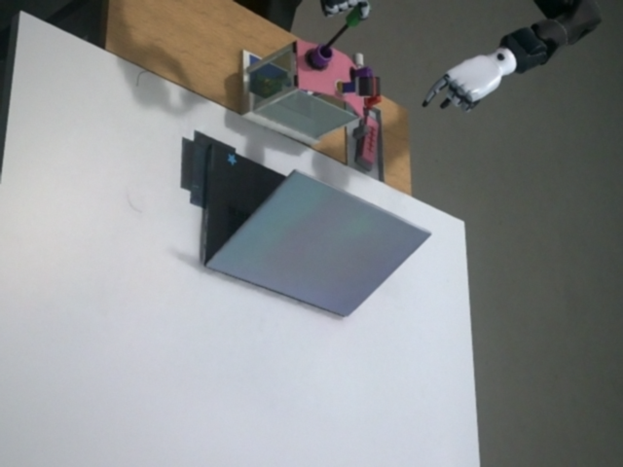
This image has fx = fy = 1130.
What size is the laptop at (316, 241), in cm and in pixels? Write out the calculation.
Real size: about 39.8 cm
Edges: (206, 202), (396, 270)
Apparent size = sqrt((396 - 206)^2 + (270 - 202)^2) = 202 px
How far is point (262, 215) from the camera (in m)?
1.96
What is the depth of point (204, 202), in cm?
206.5
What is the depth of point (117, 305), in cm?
185.0
